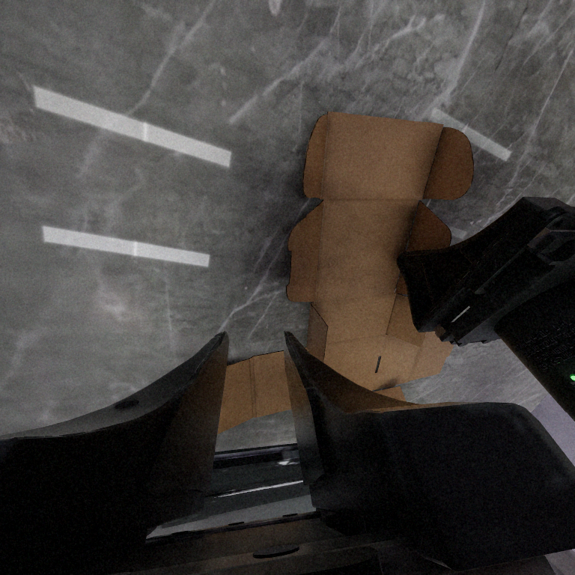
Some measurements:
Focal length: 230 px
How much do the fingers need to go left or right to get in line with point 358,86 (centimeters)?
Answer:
The side offset from the fingertips to point 358,86 works out to 8.6 cm right.
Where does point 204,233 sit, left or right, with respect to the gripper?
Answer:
From the hand's current position, point 204,233 is to the left.
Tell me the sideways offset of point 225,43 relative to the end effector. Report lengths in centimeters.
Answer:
Compared with the fingertips, point 225,43 sits off to the side by 0.4 cm left.
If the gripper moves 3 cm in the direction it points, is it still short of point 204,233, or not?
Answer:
yes
